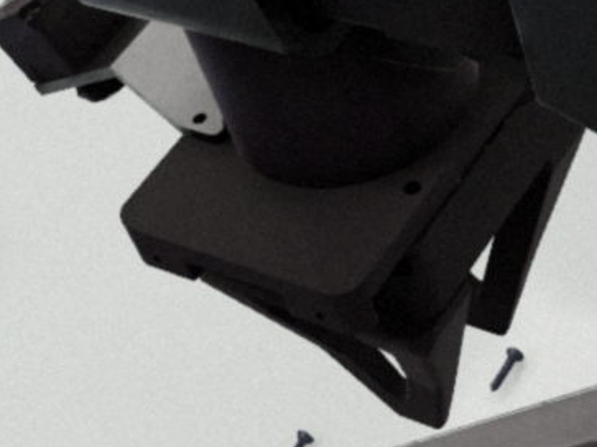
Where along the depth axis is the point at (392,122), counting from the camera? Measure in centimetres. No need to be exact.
34

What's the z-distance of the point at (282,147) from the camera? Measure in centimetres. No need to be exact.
35

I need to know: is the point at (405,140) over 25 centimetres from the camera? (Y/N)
Y

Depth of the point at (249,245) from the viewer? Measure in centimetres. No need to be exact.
35

